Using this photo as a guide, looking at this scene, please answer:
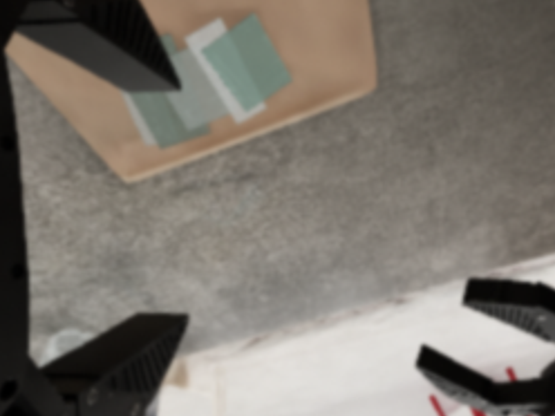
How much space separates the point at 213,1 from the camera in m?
0.25

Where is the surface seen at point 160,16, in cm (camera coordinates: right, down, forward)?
(-7.1, -12.2, 25.7)

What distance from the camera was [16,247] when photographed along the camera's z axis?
0.244 feet

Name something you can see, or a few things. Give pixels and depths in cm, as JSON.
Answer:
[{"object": "glass tile", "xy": [200, 108], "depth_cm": 29.3}, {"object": "glass pane", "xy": [251, 65], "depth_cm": 27.4}]

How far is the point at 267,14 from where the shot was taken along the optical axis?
25.8cm

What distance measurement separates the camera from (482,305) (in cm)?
24.5

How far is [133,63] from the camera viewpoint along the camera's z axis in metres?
0.15

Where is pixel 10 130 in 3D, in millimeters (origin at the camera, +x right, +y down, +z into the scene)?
(-49, -13, 75)

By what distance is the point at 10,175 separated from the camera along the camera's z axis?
0.07 meters

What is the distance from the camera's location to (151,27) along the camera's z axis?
0.513 ft

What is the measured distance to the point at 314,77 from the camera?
0.948 feet
